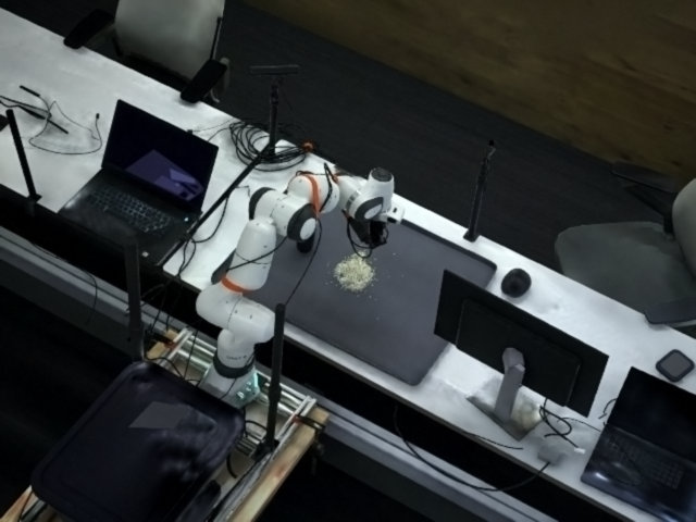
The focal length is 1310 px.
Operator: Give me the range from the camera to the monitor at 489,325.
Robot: 3.96 m
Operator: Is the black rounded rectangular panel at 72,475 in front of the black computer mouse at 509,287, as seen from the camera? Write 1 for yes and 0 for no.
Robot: 1
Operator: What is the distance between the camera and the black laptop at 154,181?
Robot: 4.58 m
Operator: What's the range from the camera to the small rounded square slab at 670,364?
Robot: 4.33 m
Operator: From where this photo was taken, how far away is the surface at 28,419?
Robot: 4.87 m
